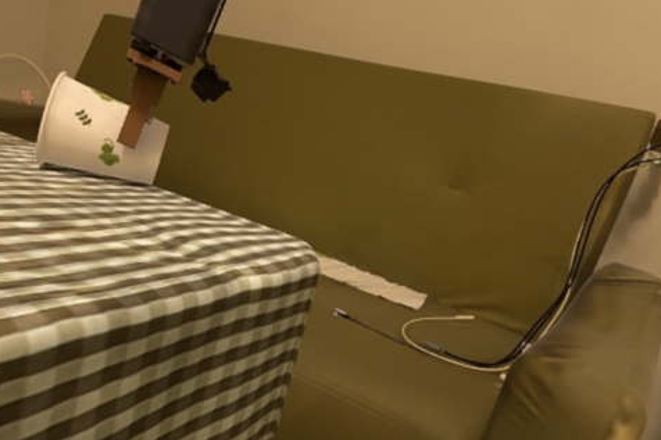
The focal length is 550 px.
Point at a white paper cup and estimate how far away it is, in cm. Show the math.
Position in the image: (84, 118)
Edges: (91, 171), (112, 98)
Span in the image = sqrt((112 - 91)^2 + (171 - 98)^2) = 76 px
Actual span: about 5.9 cm
Depth = focal length * actual span / span in the image = 550 * 5.9 / 76 = 42.7 cm
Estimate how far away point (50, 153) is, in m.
0.41
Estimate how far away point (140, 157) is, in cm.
42.7
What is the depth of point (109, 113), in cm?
41.5
